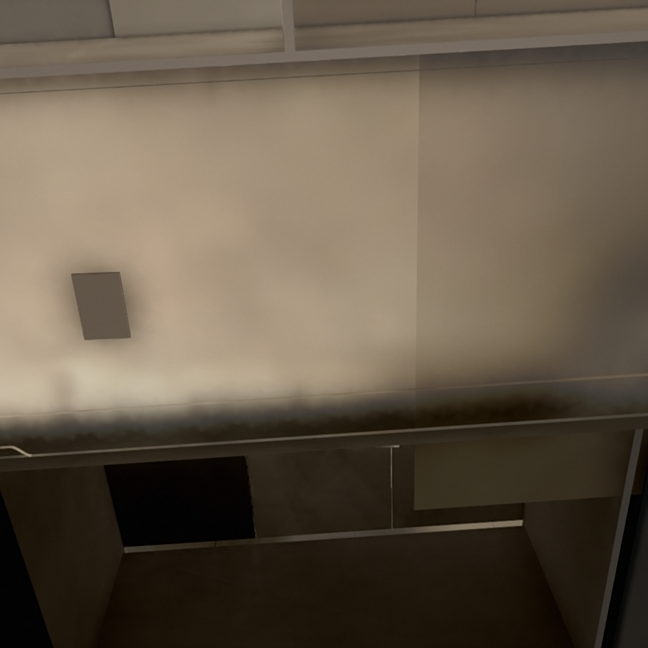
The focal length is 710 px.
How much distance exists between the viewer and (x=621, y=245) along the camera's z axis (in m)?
1.174

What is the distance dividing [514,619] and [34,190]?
61.28 inches

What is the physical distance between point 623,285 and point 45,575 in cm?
131.6

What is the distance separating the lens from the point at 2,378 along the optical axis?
123.9 cm

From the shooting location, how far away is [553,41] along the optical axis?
3.329 ft

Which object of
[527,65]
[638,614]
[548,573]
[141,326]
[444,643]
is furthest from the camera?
[548,573]

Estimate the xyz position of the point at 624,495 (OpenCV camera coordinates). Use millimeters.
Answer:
(604, 345, 1423)

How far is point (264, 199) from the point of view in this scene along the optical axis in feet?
3.645

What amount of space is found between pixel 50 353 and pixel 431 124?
74.0cm

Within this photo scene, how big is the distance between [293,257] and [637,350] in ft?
2.102

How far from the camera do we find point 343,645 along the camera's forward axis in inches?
71.10

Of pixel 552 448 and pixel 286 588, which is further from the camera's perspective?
pixel 286 588

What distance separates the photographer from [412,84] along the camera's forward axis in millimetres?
1041

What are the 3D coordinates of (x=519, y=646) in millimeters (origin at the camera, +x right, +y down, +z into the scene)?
(492, 809, 1779)

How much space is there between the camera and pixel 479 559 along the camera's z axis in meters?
2.038

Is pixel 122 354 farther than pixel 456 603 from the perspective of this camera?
No

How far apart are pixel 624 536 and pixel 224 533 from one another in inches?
44.92

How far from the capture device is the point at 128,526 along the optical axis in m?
2.109

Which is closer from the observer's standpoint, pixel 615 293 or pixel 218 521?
pixel 615 293

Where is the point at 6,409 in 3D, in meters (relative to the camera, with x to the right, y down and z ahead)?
(-0.569, 0.152, 1.268)

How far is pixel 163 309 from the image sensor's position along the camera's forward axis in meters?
1.192

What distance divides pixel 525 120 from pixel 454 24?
0.903 feet

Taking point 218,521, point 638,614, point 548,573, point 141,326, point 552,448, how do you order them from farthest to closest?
1. point 218,521
2. point 548,573
3. point 638,614
4. point 552,448
5. point 141,326
